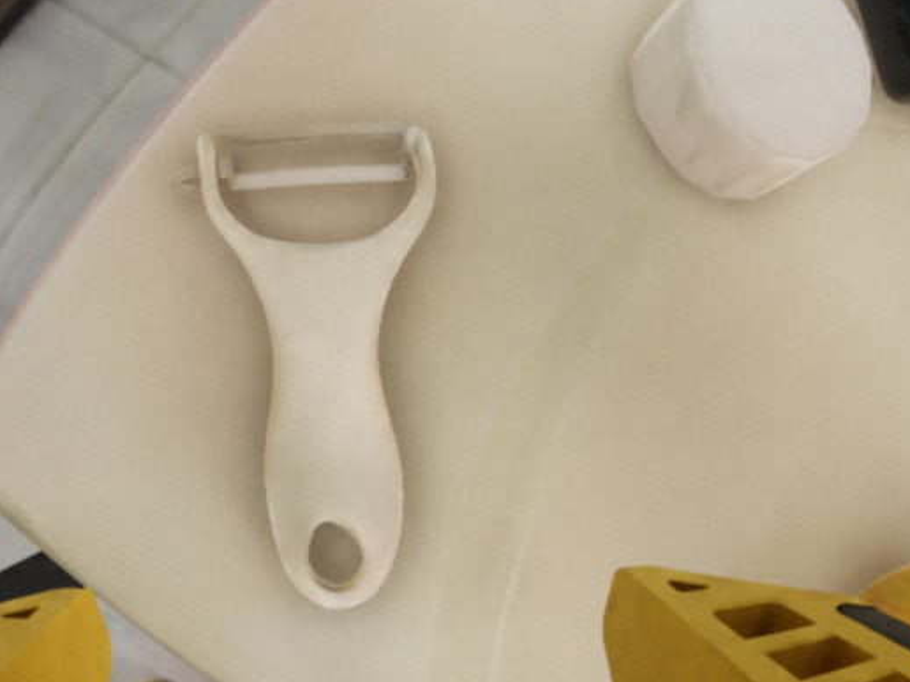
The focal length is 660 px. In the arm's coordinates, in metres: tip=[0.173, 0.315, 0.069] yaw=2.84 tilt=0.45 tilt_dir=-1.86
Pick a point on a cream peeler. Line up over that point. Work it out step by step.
Cream peeler: at (328, 388)
Spot straight below the gripper: (354, 525)
Gap right in the image ~ -0.005 m
Gap up in the image ~ 0.032 m
Image right, in the arm's axes = (cos(yaw), sin(yaw)) = (cos(2.84), sin(2.84)) = (-0.955, 0.297)
Image up, in the arm's axes = (-sin(yaw), cos(yaw)) = (-0.297, -0.955)
Move = gap right * image right + gap up * image up = -0.005 * (-0.955, 0.297) + 0.032 * (-0.297, -0.955) = (-0.005, -0.032) m
Target = tip + move = (0.173, 0.315) + (-0.005, -0.032) = (0.168, 0.283) m
Length of the move = sqrt((-0.005)**2 + (-0.032)**2) = 0.032 m
Lined up before moving (within 0.02 m)? 0.032 >= 0.02, so no
